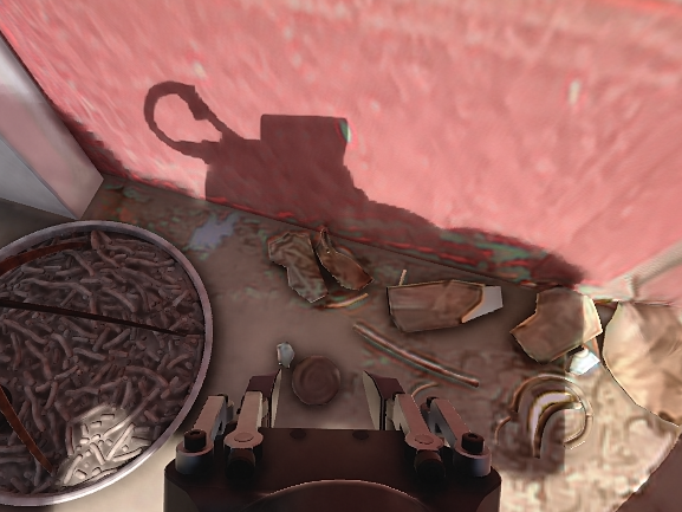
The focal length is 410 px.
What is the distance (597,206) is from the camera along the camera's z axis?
7.89 inches

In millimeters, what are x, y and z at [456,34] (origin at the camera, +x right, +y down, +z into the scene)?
(39, -76, 145)

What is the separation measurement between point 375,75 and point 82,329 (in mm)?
215

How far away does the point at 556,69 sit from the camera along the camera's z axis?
14.8cm

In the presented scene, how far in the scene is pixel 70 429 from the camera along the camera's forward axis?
0.695 feet

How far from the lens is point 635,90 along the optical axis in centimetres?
14.8

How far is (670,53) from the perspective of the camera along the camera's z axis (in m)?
0.14

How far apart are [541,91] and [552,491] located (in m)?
0.21

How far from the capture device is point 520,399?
9.67 inches

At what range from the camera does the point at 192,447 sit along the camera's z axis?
107 mm

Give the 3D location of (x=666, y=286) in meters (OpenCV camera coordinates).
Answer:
(0.186, 0.018, 0.243)

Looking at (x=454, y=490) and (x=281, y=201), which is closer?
(x=454, y=490)

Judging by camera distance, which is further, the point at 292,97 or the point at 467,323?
the point at 467,323

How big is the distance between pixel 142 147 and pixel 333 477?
0.735ft

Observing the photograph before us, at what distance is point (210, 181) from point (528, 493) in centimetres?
26.2

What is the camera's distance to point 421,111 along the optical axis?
0.18 m
